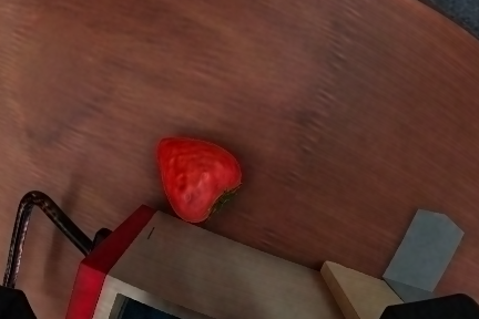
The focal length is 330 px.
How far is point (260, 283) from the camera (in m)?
0.15
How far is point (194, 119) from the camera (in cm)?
19.0
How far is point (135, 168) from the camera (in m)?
0.19
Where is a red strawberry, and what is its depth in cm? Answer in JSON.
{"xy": [193, 181], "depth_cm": 15.2}
